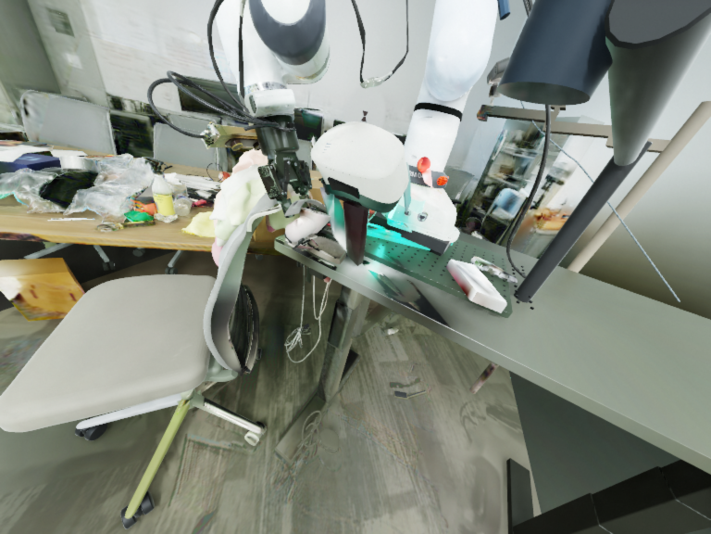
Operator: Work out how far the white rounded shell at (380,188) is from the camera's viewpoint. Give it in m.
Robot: About 0.374 metres
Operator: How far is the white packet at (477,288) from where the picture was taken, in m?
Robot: About 0.413 metres
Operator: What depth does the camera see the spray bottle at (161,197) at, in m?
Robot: About 0.953 metres
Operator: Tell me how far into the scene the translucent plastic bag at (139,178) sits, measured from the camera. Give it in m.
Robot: About 0.917 metres
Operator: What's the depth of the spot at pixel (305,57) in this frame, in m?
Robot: About 0.329 metres
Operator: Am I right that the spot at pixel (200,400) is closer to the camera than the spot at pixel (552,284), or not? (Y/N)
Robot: N
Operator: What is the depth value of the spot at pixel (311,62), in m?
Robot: About 0.354 metres
